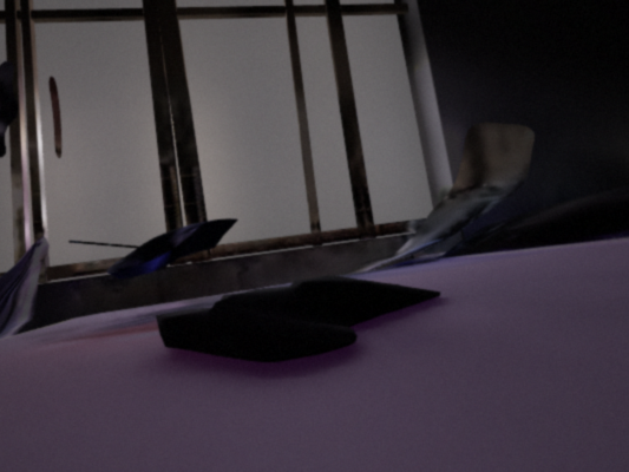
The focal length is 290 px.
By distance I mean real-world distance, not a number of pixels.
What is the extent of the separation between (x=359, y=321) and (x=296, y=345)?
0.053 metres

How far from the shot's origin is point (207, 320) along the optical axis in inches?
5.32

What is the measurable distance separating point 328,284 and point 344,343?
0.208ft

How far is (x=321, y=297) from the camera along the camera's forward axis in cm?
16.6

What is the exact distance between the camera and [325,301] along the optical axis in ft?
0.527

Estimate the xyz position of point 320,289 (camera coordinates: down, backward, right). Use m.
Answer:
(0.032, -0.172, 0.003)

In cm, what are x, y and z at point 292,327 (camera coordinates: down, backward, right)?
(3.7, -11.7, -1.0)

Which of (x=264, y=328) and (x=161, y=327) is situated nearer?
(x=264, y=328)

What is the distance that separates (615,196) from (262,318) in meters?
0.936

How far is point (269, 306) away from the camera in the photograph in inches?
5.86

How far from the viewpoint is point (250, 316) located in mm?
132

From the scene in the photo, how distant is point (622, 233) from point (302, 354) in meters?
0.739

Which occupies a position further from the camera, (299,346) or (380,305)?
(380,305)

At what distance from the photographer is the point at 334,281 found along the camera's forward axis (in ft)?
0.598

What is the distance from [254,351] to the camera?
0.348 feet

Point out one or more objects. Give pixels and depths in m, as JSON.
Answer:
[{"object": "black rag", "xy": [262, 333], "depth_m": 0.111}]

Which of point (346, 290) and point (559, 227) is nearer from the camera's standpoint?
point (346, 290)

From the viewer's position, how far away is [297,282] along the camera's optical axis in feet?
0.674
